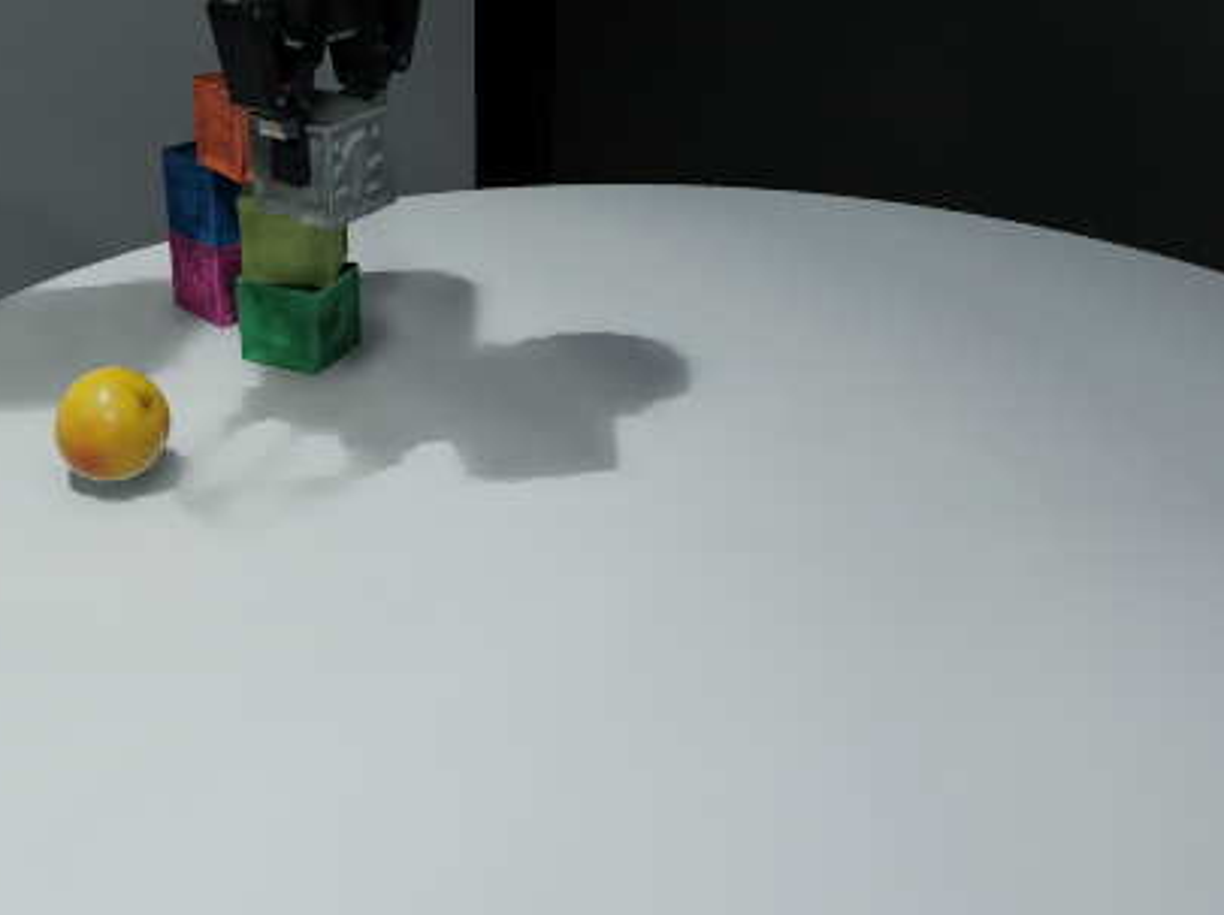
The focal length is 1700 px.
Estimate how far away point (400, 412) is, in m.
0.97
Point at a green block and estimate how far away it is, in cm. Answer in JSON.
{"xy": [312, 327], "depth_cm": 99.8}
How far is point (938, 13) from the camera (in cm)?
154.3
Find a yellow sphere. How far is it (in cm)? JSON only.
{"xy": [104, 427], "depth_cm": 86.5}
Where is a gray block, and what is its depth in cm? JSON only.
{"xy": [355, 134], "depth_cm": 86.1}
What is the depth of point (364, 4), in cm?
85.0
